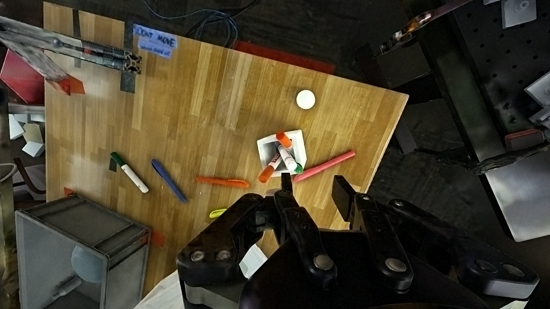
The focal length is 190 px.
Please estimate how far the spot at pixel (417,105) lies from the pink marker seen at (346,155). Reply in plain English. Taking depth into account, the spot at pixel (417,105) and the pink marker seen at (346,155) are 892 mm apart.
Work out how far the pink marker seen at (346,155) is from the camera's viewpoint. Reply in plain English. The distance from the camera to the pink marker seen at (346,155) is 380 mm.
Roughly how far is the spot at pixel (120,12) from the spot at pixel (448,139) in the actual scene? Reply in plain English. The spot at pixel (448,139) lies at a distance from the spot at pixel (120,12) of about 1903 mm.
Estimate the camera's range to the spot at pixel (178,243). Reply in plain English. Along the camera's viewing axis, the spot at pixel (178,243) is 536 mm out.
